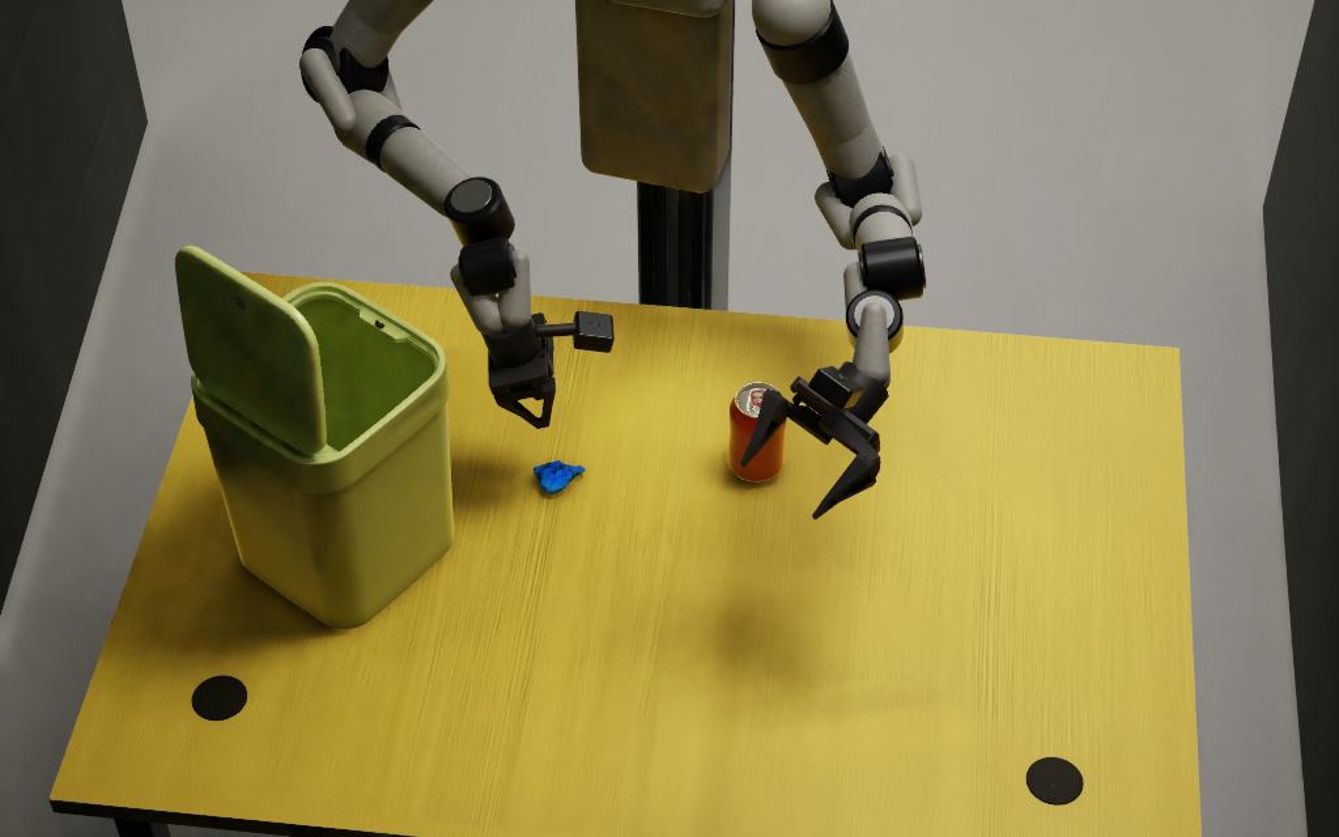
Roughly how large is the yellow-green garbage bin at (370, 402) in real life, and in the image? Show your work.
Physical size ≈ 37.6 cm
Edge pixels: (306, 285), (355, 627)
Apparent size = √((355 − 306)² + (627 − 285)²) = 345 px
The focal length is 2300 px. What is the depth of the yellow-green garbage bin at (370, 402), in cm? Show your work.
Distance = focal length × physical size / apparent size = 2300 × 37.6 / 345 = 250.7 cm
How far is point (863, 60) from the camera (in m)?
4.390
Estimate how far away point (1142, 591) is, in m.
2.557
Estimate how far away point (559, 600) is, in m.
2.549
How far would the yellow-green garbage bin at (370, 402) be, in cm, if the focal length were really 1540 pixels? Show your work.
Distance = focal length × physical size / apparent size = 1540 × 37.6 / 345 = 167.8 cm
